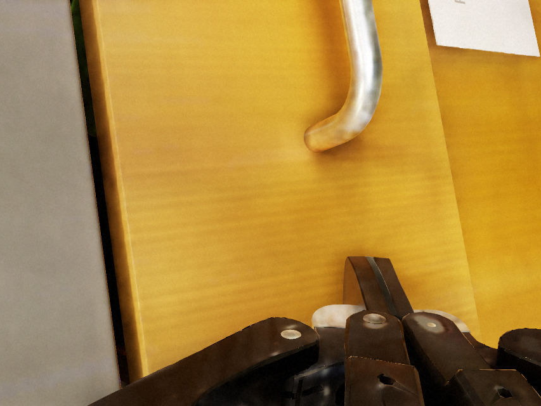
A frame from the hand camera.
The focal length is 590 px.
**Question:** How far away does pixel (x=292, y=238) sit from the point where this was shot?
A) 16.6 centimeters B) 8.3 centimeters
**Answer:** A) 16.6 centimeters

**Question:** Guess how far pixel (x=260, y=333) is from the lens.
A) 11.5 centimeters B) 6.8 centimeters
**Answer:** A) 11.5 centimeters

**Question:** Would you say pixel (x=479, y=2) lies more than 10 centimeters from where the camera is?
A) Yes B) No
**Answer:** A) Yes

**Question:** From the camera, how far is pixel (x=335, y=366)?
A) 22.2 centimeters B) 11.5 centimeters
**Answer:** B) 11.5 centimeters

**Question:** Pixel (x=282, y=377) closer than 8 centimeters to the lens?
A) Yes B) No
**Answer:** B) No

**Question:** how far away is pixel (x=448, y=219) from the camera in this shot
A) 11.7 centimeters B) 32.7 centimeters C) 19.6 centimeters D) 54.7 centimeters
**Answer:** C) 19.6 centimeters

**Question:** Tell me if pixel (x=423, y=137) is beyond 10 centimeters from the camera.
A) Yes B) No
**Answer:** A) Yes

